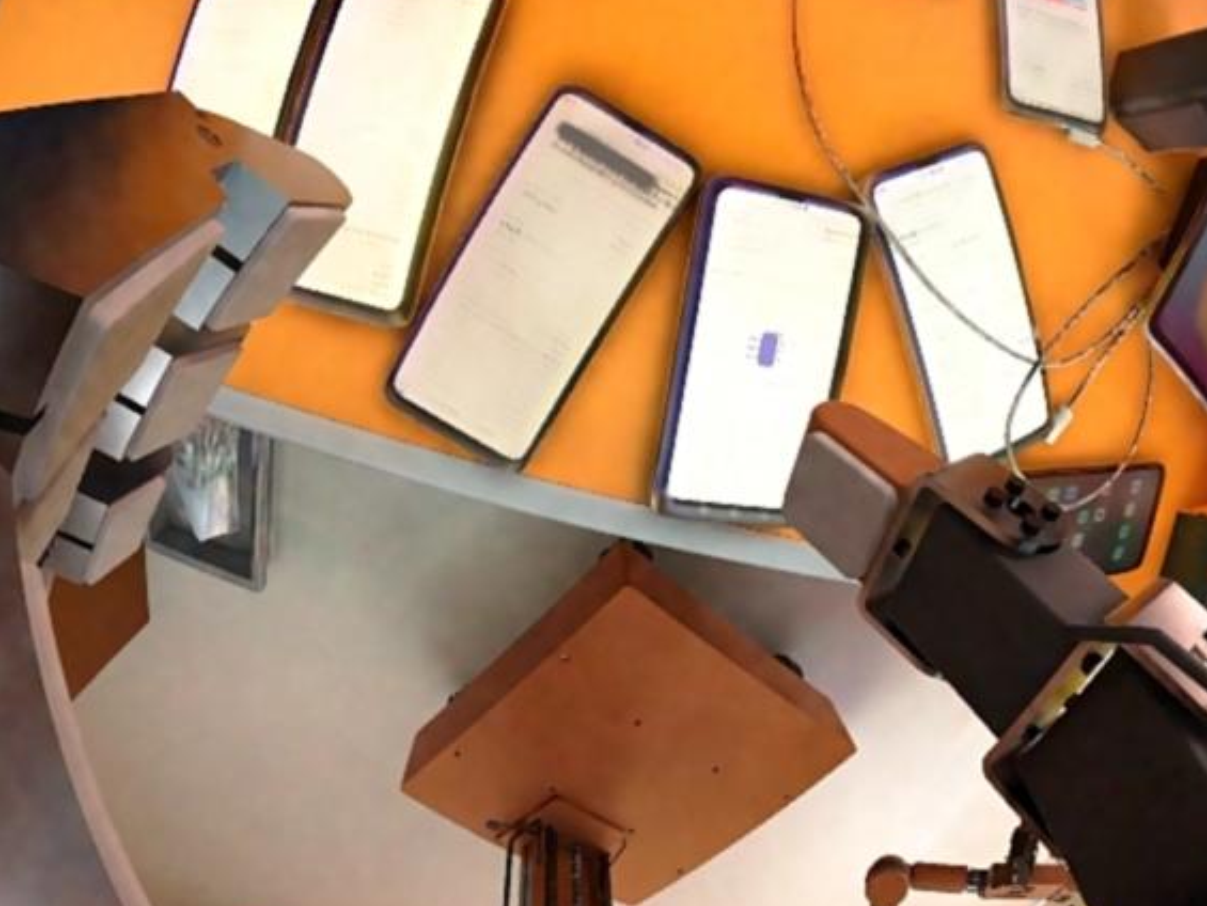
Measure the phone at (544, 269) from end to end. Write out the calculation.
True size ≈ 17.3 cm
Endpoints: (442, 436), (636, 119)
Size in the image = √((636 − 442)² + (436 − 119)²) = 372 px
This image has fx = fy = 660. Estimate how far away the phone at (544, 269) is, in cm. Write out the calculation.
Depth = focal length × true size / size in the image = 660 × 17.3 / 372 = 30.7 cm
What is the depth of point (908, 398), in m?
0.338
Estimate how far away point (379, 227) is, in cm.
27.4
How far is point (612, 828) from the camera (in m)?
1.004
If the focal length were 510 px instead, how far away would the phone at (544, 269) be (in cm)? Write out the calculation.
Depth = focal length × true size / size in the image = 510 × 17.3 / 372 = 23.7 cm
